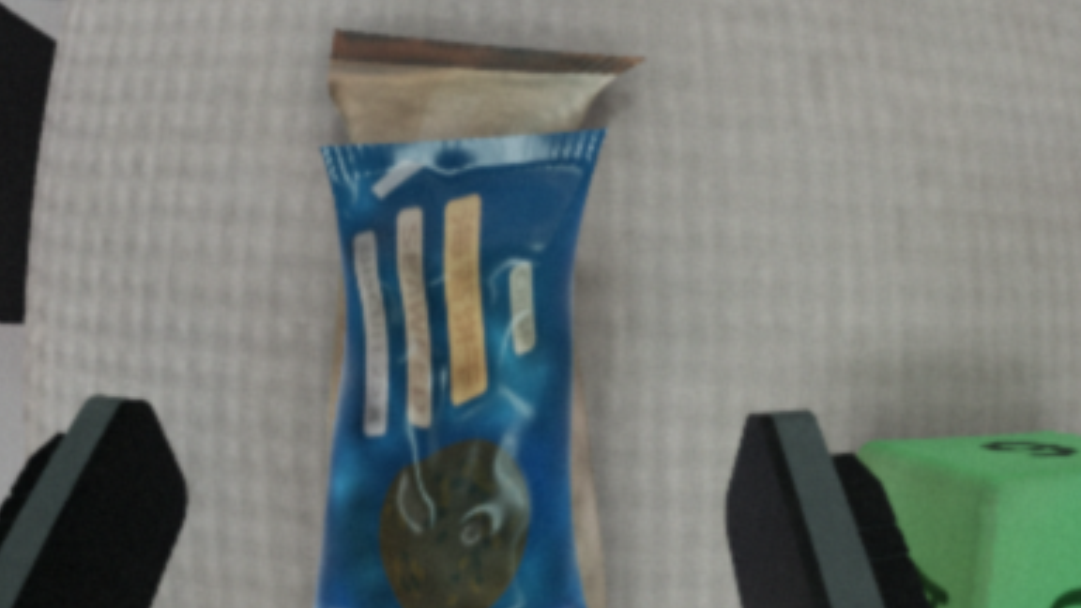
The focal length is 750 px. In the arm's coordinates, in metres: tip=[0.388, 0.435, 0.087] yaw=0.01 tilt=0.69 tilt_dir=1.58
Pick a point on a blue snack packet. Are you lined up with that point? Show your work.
Blue snack packet: at (477, 550)
Going straight down, the gripper lands at: (471, 417)
Error right in the image ≈ 0.002 m
Error up in the image ≈ -0.024 m
Image right, in the arm's axes = (cos(yaw), sin(yaw)) = (cos(0.01), sin(0.01)) = (1.000, 0.010)
Image up, in the arm's axes = (-sin(yaw), cos(yaw)) = (-0.010, 1.000)
Move = error right · image right + error up · image up = 0.002 · (1.000, 0.010) + (-0.024) · (-0.010, 1.000) = (0.002, -0.024) m
Target = tip + move = (0.388, 0.435) + (0.002, -0.024) = (0.390, 0.411) m
Distance to move = √(0.002² + (-0.024)²) = 0.024 m
Lined up (within 0.02 m)? 0.024 ≥ 0.02, so no
